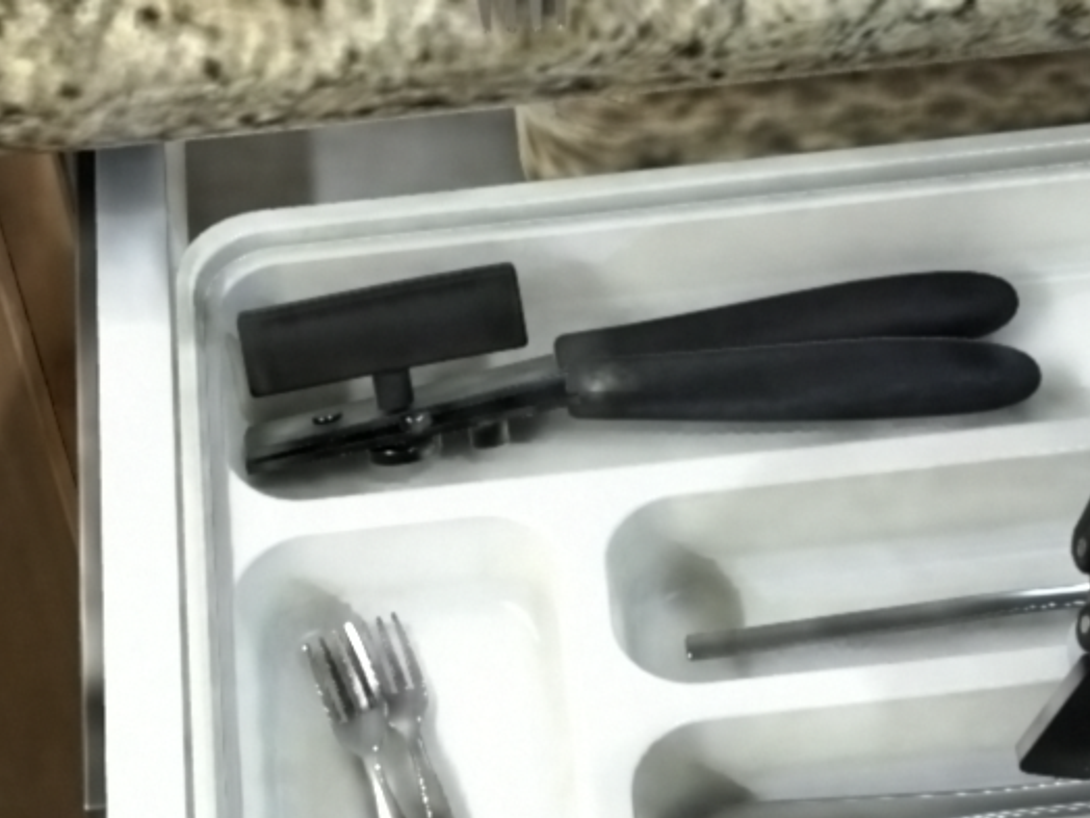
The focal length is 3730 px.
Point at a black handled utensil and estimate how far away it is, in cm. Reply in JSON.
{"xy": [774, 365], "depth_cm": 95.7}
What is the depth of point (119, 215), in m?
0.968
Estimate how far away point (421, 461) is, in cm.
97.0
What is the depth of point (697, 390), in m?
0.955
